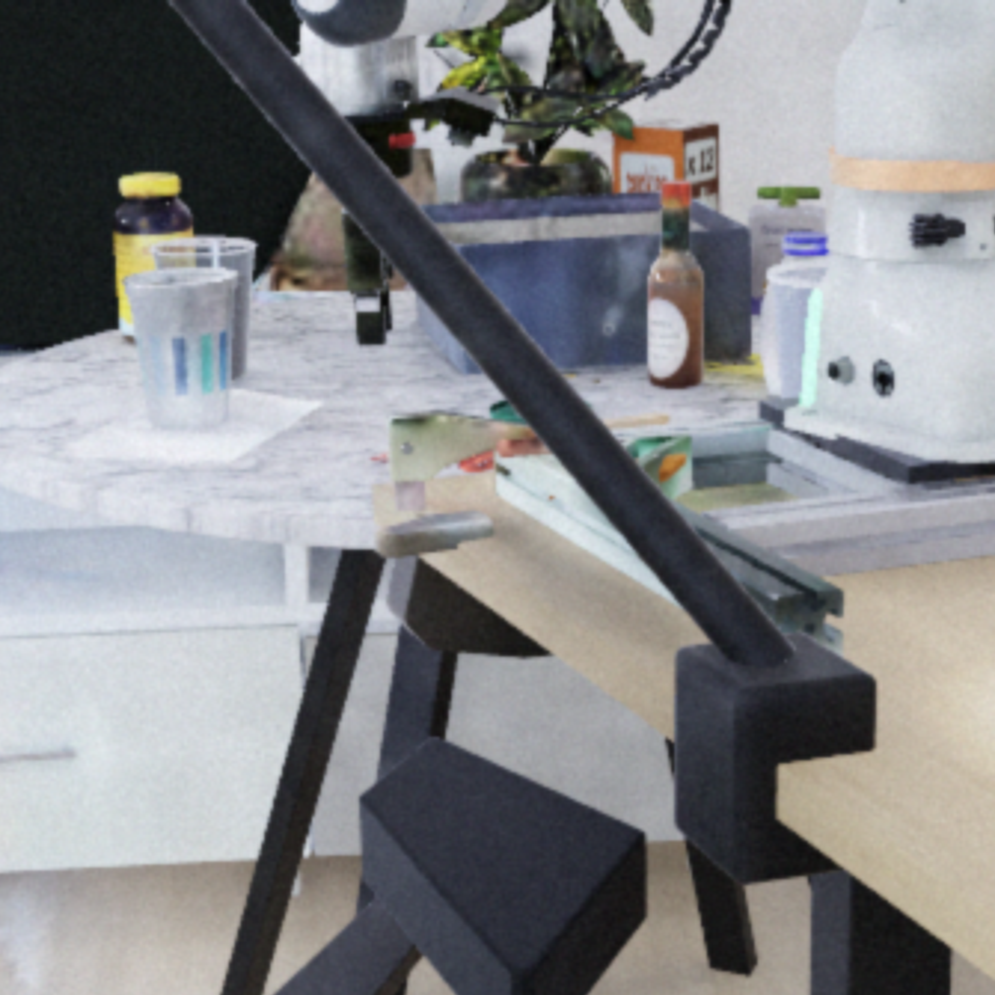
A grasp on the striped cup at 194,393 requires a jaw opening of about 0.08 metres.
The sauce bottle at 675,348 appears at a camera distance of 2.16 metres.
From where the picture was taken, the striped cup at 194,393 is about 2.03 metres away.
